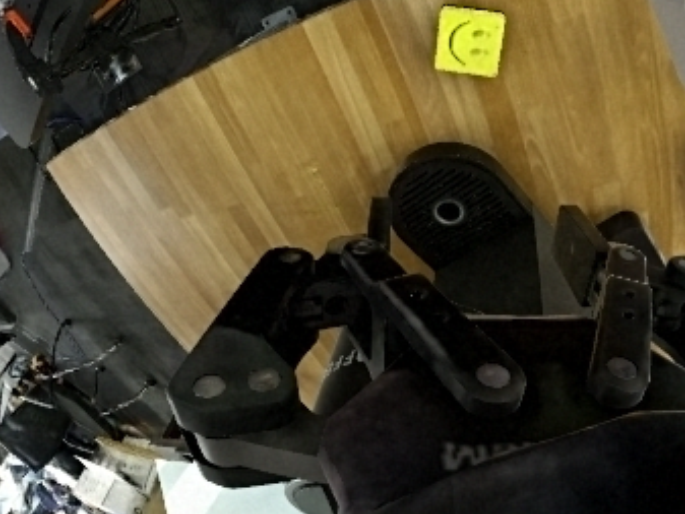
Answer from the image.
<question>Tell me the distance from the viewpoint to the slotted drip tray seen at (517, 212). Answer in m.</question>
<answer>0.392m</answer>
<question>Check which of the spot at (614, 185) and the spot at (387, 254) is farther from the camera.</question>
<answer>The spot at (614, 185)</answer>
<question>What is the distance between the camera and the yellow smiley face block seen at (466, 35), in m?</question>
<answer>0.310m</answer>
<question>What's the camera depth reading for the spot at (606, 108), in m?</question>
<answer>0.331m</answer>
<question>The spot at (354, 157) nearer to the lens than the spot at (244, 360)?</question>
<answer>No</answer>
